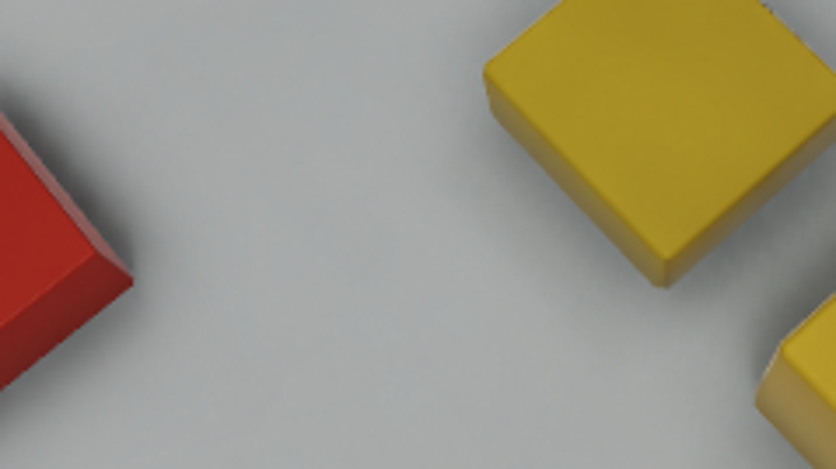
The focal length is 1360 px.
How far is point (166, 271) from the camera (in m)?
0.15
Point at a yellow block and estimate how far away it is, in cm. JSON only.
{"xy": [711, 78], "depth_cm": 14.4}
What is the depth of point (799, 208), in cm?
15.4
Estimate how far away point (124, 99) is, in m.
0.16
